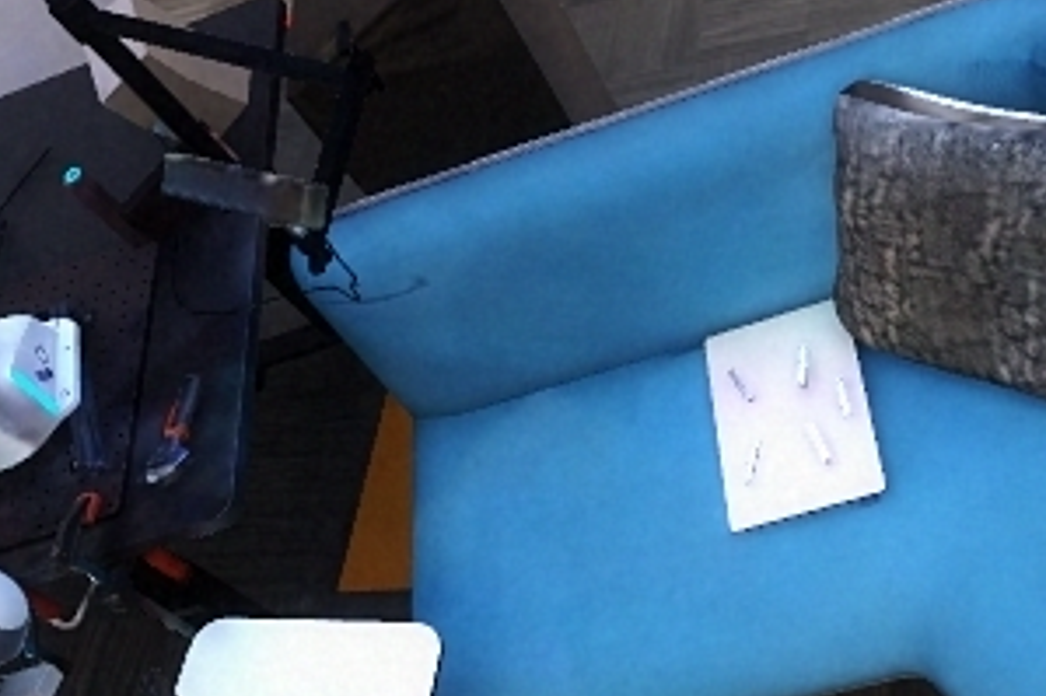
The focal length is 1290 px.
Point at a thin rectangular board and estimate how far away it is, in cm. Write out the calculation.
Location: (792, 449)
Endpoints: (717, 431), (867, 398)
Size in pixels = sqrt((867 - 717)^2 + (431 - 398)^2) = 154 px
Real size: about 20.2 cm
Distance = focal length * real size / size in pixels = 1290 * 20.2 / 154 = 169.2 cm
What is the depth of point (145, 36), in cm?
148.7
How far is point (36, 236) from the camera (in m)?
1.92
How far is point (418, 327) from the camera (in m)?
1.73
